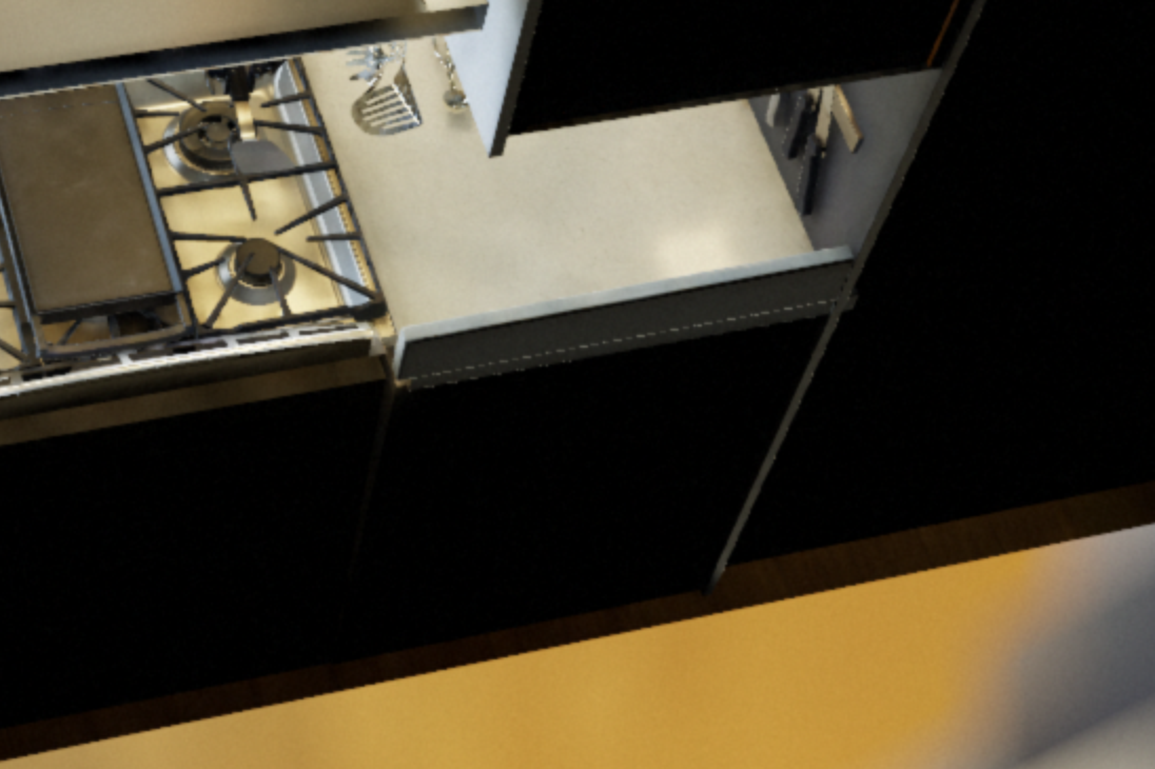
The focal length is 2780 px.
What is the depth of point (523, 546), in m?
4.48
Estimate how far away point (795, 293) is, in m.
4.01
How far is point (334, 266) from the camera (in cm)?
402.1
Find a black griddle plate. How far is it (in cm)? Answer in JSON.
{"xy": [74, 167], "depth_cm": 395.0}
